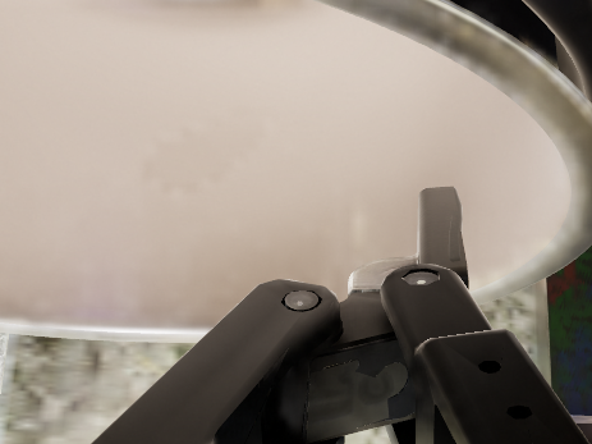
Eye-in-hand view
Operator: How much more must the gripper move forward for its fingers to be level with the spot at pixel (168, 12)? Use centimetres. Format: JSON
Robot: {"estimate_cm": 13.7}
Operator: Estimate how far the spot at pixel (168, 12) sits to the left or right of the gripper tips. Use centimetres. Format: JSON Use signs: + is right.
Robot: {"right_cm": -10.4}
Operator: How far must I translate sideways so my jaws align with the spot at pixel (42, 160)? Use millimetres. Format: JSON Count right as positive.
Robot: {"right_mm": -135}
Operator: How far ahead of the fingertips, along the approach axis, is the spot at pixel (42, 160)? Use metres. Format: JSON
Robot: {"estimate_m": 0.087}
